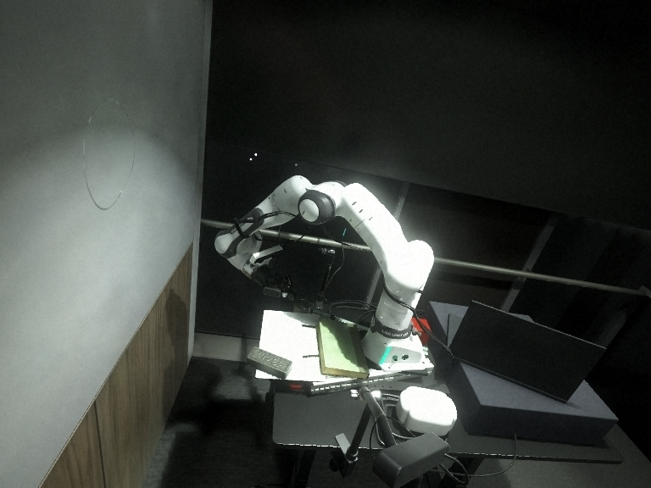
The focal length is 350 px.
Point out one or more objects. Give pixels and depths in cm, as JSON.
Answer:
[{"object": "green thick book", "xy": [335, 351], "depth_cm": 107.0}, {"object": "laptop", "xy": [554, 375], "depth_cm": 100.0}, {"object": "grey rectangular block", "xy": [268, 365], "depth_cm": 97.7}, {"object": "thin rectangular slab", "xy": [280, 333], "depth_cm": 114.1}, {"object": "white case", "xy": [424, 409], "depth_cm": 93.8}]

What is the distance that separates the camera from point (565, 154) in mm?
1811

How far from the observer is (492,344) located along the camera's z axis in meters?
1.03

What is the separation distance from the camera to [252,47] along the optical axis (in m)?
1.51

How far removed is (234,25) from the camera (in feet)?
4.82

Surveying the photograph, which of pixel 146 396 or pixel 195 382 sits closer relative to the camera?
pixel 146 396

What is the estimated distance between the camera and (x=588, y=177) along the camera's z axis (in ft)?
6.16

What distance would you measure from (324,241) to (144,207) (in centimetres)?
107.8

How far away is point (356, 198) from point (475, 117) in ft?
3.57

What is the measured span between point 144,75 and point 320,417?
3.342ft

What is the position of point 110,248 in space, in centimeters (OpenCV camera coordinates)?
(-53.1, 1.2, 85.7)

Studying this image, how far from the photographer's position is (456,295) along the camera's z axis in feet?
7.69

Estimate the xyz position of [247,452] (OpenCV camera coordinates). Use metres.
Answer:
(-0.394, 1.051, 1.744)

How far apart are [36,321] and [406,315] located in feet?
2.85

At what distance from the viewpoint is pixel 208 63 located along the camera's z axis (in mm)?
1472

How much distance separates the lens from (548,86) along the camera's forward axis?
1654mm

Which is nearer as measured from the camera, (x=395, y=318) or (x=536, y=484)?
(x=395, y=318)

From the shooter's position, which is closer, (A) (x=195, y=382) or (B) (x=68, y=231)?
(B) (x=68, y=231)
